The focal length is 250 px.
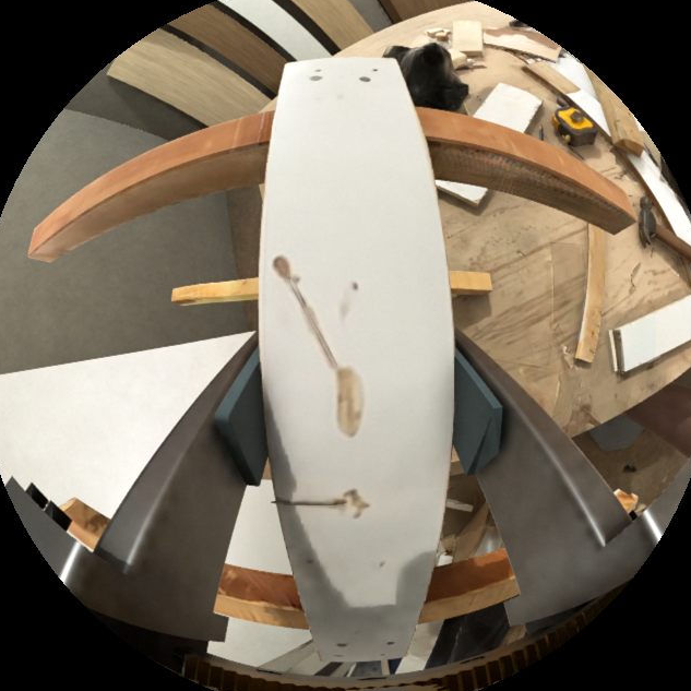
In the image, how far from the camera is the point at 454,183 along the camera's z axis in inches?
12.62

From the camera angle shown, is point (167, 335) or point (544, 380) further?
point (167, 335)

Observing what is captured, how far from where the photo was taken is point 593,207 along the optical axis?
0.08 m

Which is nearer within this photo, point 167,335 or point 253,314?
point 167,335

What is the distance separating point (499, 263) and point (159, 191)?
1.291ft

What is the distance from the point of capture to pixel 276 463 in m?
0.06

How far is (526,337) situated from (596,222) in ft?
0.77

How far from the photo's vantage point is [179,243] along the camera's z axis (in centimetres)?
136.2

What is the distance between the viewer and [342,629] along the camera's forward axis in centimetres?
5.7

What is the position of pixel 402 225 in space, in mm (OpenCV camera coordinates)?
(14, -29, 55)

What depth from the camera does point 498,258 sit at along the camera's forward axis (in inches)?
12.35

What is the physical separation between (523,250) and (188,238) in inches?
73.97

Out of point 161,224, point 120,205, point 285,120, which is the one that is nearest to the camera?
point 285,120

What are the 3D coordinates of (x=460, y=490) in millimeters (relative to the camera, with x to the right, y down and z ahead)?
(540, 684, 979)

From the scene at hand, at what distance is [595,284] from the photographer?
22.7 centimetres

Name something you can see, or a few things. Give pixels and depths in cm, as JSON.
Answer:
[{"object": "wooden slat", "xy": [594, 247], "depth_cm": 22.1}]

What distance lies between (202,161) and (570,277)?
1.396 feet

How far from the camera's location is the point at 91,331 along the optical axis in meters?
0.77
